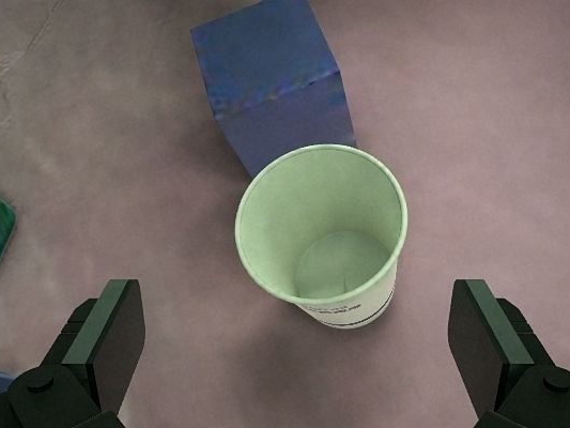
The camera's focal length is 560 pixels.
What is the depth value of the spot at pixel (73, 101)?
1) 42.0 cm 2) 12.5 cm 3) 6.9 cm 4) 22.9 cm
1)
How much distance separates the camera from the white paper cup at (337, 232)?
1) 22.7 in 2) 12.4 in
2)
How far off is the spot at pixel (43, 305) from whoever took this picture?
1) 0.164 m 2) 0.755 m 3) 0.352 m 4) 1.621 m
3)
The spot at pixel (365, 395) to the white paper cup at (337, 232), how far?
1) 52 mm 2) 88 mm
2)
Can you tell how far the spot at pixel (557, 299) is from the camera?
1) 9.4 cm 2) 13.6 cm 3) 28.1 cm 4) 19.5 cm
3)
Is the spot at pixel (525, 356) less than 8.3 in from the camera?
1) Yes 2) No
1)
